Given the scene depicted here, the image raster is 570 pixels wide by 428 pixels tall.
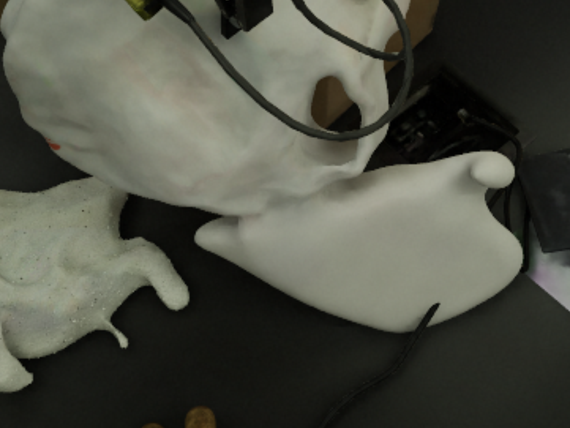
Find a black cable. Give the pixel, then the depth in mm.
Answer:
(346,400), 934 mm

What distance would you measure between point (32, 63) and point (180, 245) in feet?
1.07

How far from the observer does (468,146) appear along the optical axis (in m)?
1.12

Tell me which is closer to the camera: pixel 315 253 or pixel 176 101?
pixel 176 101

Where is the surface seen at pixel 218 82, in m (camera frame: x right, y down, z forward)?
(-0.054, -0.108, 0.803)

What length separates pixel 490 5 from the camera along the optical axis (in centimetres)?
122.5

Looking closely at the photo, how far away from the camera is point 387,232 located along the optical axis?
0.90 metres

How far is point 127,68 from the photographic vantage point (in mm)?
774

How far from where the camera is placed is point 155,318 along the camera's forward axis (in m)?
1.00

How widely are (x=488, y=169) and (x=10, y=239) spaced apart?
0.48 m

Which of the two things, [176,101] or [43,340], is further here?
[43,340]

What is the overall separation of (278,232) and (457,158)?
0.18 metres

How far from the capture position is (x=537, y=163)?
43.02 inches

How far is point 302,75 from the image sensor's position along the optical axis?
79.7 centimetres

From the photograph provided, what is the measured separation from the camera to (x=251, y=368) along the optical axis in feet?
3.19

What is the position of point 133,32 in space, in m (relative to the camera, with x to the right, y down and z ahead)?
(-0.119, -0.143, 0.770)

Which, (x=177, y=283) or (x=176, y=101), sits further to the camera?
(x=177, y=283)

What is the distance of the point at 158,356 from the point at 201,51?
1.094 feet
